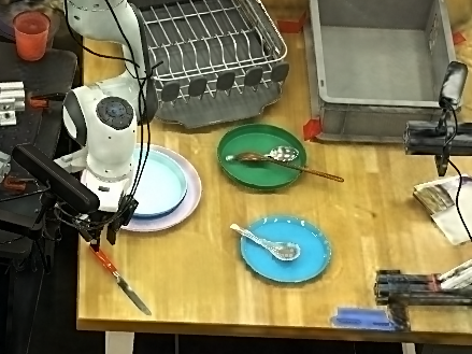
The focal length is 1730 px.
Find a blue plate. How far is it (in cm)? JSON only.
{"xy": [265, 264], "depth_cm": 338.6}
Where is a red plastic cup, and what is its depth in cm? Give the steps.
Pixel: (28, 50)
Endpoints: (31, 10), (31, 61)
Size in the image = 61 - 10 = 51 px
Physical size ≈ 10.7 cm
Depth = focal length · physical size / size in the image = 1730 · 10.7 / 51 = 363.0 cm
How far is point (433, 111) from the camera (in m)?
3.548
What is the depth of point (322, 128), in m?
3.623
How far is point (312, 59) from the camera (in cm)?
378.0
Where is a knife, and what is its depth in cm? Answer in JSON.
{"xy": [129, 293], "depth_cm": 333.0}
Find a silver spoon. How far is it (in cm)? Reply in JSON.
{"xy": [280, 253], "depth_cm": 340.1}
